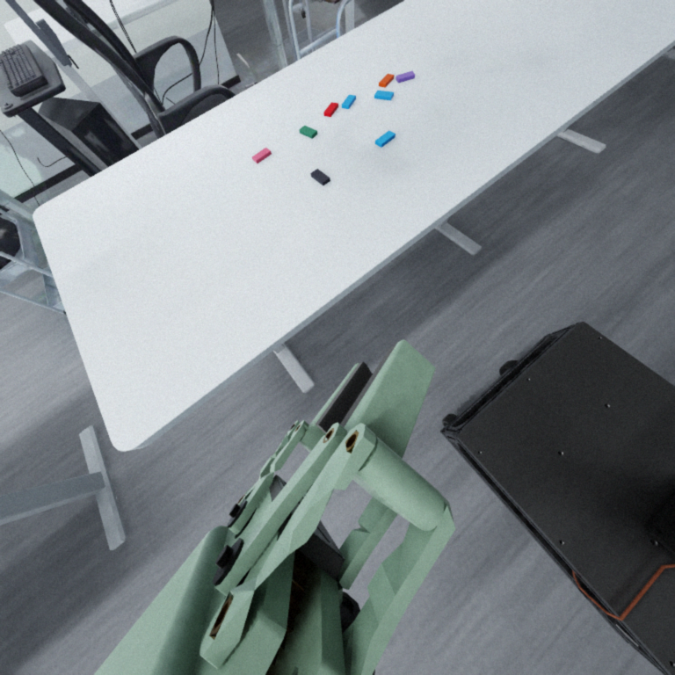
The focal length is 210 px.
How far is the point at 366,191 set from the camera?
0.428m

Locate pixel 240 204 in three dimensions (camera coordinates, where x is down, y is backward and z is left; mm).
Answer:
(-293, -456, 214)

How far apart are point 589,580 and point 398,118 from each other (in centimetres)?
112.7

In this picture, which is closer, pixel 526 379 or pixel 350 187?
pixel 350 187

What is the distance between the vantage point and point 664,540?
44.9 cm

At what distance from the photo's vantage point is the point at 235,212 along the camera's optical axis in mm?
450

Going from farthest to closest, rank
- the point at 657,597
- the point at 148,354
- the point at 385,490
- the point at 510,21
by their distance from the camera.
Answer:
the point at 510,21, the point at 657,597, the point at 148,354, the point at 385,490

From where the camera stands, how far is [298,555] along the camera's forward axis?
6.7 centimetres

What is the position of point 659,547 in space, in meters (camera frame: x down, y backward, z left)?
(0.462, -0.457, -0.710)

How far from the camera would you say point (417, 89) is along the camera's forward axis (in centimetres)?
52.2

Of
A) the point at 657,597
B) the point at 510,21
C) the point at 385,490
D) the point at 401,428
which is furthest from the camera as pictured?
the point at 510,21

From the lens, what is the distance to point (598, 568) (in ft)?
1.497

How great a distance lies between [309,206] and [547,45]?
2.477 ft

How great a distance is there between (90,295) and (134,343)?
0.172 m

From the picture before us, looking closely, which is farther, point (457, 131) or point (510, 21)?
point (510, 21)

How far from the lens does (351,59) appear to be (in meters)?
0.603

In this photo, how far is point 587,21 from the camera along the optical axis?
538 millimetres

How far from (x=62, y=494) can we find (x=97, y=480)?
119mm

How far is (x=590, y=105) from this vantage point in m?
0.444

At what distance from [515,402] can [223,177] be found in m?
0.950

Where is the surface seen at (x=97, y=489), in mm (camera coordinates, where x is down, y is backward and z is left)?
(681, -926, 1073)

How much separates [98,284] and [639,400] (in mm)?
1320

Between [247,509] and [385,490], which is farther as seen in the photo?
[247,509]
